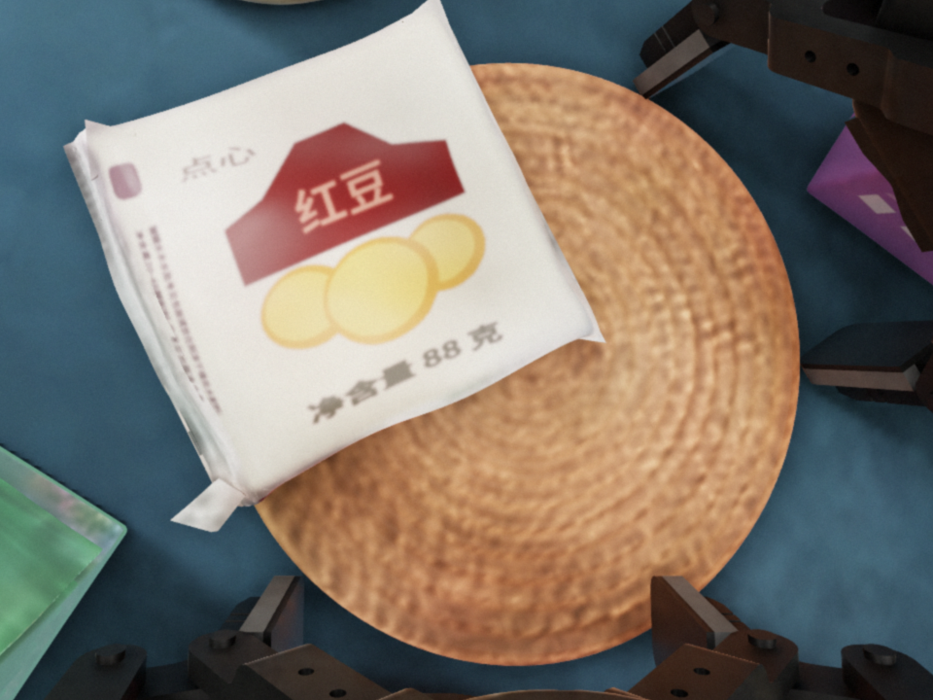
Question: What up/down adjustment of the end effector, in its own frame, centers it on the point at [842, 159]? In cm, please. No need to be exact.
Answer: It's 12 centimeters up in the gripper's frame.

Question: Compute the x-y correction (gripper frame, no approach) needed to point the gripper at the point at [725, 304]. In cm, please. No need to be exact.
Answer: You'd move 7 centimeters right and 8 centimeters up.

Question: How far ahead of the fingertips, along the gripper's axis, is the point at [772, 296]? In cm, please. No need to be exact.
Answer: That'd be 1 centimeter.

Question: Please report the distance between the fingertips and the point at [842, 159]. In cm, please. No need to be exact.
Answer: roughly 16 centimeters

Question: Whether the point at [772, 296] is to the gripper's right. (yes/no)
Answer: yes

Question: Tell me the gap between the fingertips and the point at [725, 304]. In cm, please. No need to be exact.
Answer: Around 10 centimeters, I'd say.

